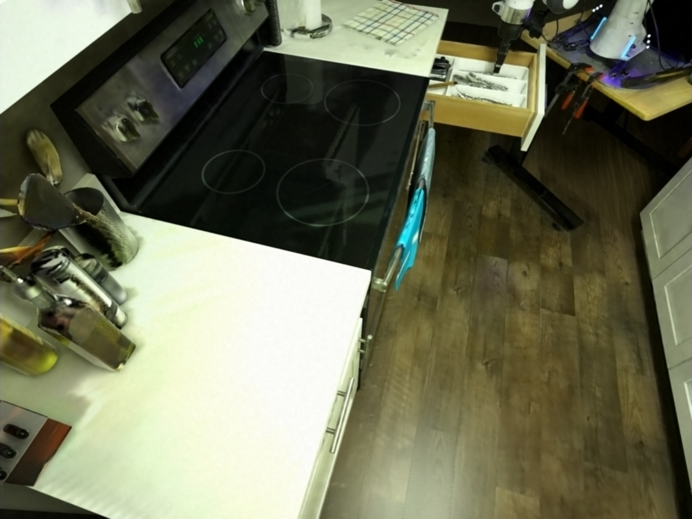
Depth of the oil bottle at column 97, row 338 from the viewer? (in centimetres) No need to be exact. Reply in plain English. Roughly 63cm.
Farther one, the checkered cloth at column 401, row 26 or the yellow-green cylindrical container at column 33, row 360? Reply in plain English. The farther one is the checkered cloth.
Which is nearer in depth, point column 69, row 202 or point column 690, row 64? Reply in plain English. point column 69, row 202
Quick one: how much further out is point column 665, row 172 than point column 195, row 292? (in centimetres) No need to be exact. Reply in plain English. 139cm more distance.
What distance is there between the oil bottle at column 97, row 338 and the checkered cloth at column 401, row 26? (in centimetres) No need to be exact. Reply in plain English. 140cm
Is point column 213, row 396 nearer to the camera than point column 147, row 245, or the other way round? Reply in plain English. Point column 213, row 396 is closest.
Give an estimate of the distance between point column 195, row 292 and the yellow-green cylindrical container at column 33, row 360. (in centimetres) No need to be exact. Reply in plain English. Around 28cm.
